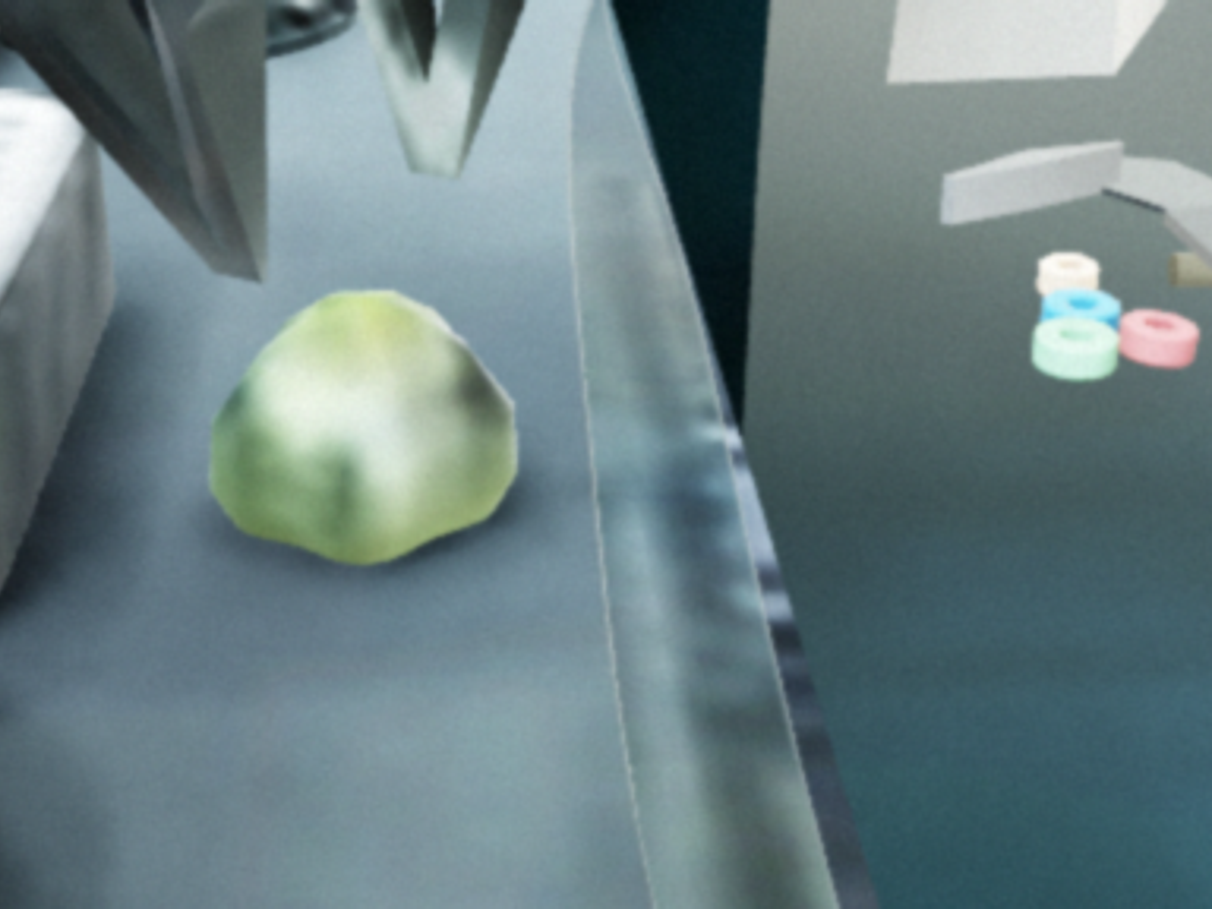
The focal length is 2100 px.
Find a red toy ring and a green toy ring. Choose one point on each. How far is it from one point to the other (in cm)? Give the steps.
Red toy ring: at (1153, 342), depth ≈ 94.3 cm
Green toy ring: at (1068, 336), depth ≈ 95.7 cm
Offset across the image ≈ 3.6 cm
Depth offset = 95.7 − 94.3 = 1.4 cm
Straight-line distance = √(offset across the image² + depth offset²) = √(3.6² + 1.4²) = 3.9 cm
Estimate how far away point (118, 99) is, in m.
0.321
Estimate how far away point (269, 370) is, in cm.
36.8
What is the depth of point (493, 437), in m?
0.375
